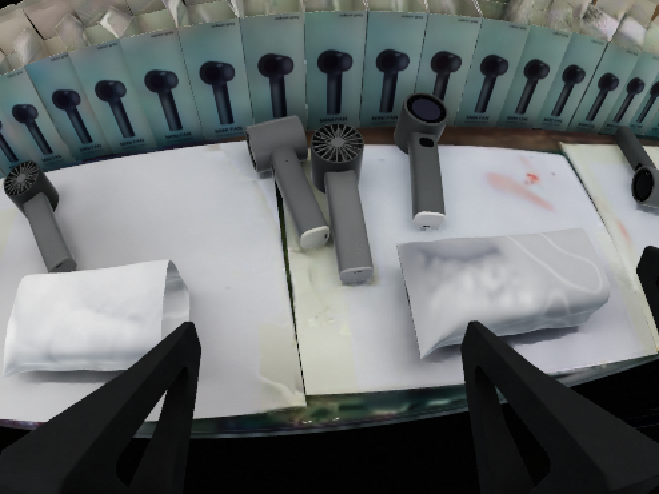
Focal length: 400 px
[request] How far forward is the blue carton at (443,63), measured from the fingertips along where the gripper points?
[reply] 41.1 cm.
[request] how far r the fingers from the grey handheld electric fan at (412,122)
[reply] Around 36.4 cm to the grey handheld electric fan at (412,122).
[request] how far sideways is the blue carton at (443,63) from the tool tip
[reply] Maybe 14.4 cm to the right.
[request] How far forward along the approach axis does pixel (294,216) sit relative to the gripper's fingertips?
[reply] Looks like 25.2 cm.
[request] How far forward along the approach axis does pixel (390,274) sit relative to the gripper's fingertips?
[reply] Pixel (390,274) is 21.9 cm ahead.
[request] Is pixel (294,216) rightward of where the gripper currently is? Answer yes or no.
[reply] No
